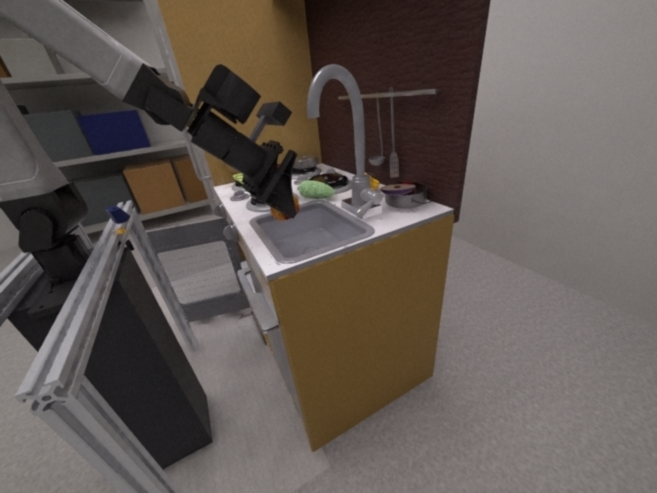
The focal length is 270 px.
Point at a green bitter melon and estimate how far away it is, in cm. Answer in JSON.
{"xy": [309, 187], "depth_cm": 64.2}
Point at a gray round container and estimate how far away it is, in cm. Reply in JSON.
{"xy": [416, 198], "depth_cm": 54.4}
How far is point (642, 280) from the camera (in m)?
0.85
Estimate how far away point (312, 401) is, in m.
0.56
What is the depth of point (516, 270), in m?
1.15
